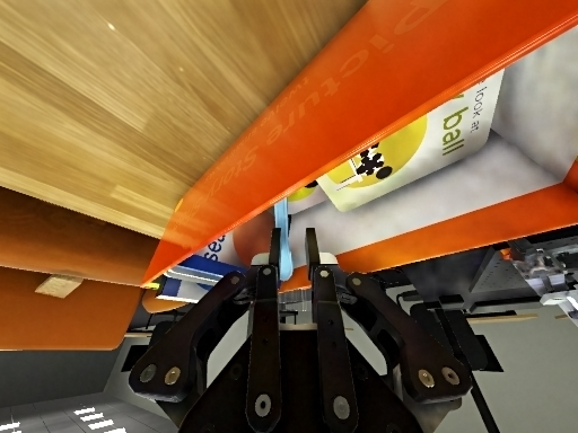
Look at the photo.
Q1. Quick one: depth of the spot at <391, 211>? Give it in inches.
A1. Roughly 5 in from the viewpoint.

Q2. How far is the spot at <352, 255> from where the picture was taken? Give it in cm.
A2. I'd say 14 cm.

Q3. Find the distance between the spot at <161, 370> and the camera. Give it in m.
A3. 0.07 m, roughly.

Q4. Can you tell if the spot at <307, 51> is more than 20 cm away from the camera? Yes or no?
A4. no

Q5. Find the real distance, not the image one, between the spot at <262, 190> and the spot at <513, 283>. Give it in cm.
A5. Just about 83 cm.

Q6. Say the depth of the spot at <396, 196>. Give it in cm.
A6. 14 cm from the camera.

